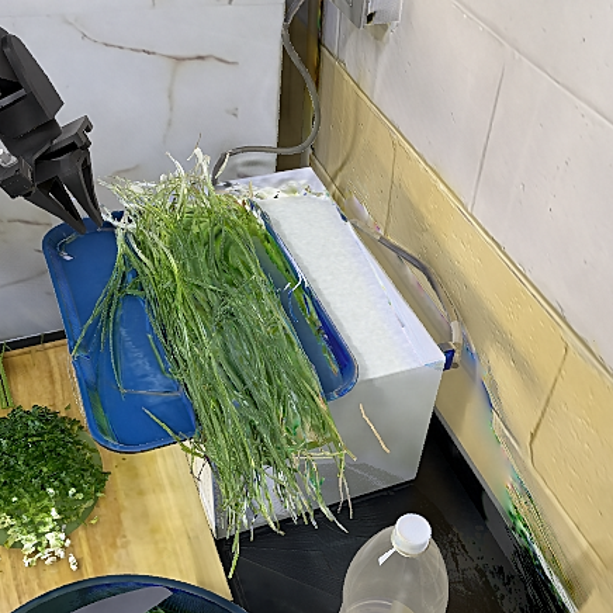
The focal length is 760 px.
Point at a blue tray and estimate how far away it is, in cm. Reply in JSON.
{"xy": [130, 429], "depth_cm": 77.6}
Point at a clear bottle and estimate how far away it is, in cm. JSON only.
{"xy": [412, 589], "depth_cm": 64.6}
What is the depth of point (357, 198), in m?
1.202
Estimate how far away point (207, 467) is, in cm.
88.6
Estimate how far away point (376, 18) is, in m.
0.928
